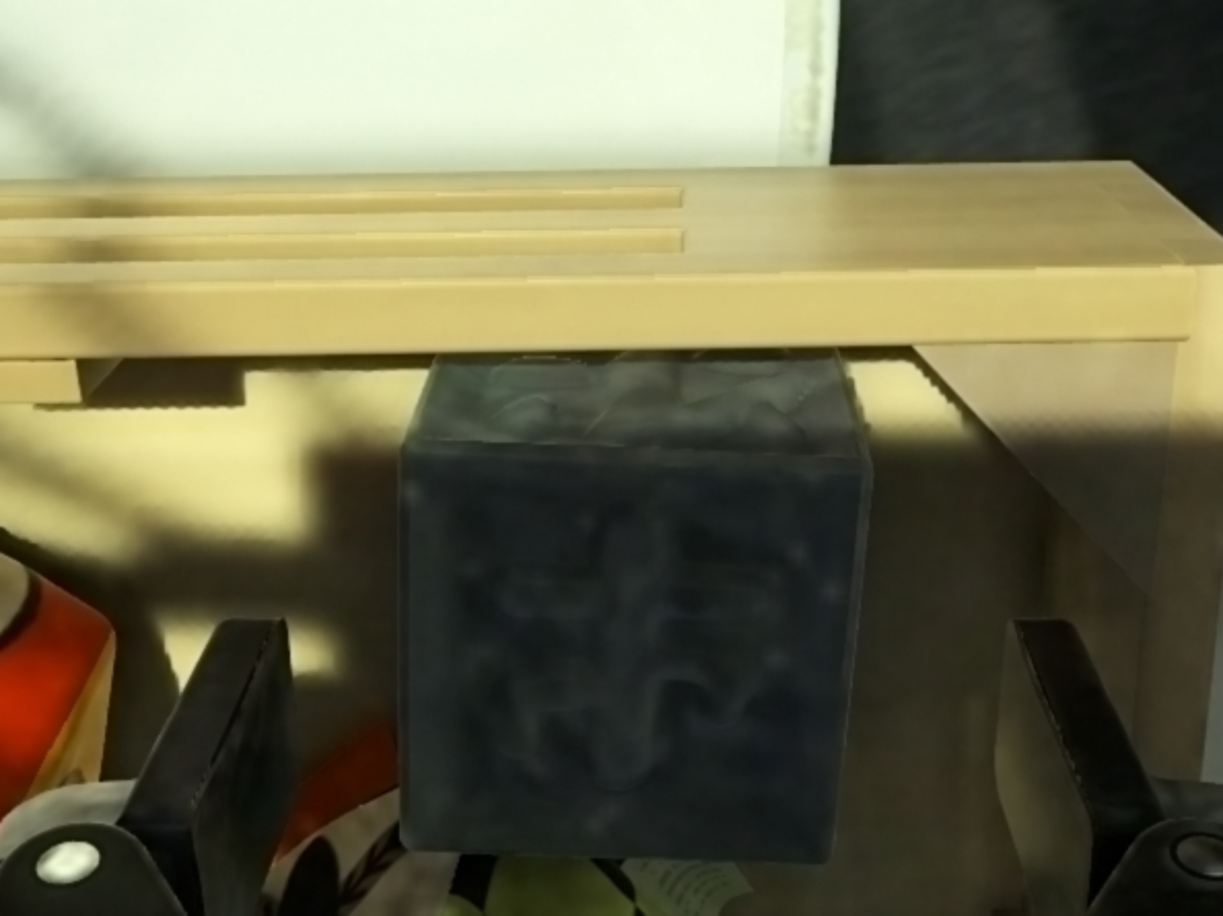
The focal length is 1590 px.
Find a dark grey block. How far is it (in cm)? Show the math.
Location: (567, 667)
Opposite edges: (397, 606), (860, 606)
Size in the image = 860 - 397 = 463 px
Physical size ~ 5.4 cm
Depth = focal length * physical size / size in the image = 1590 * 5.4 / 463 = 18.5 cm
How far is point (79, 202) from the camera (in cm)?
21.4
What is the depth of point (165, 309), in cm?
17.7
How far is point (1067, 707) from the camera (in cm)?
15.1
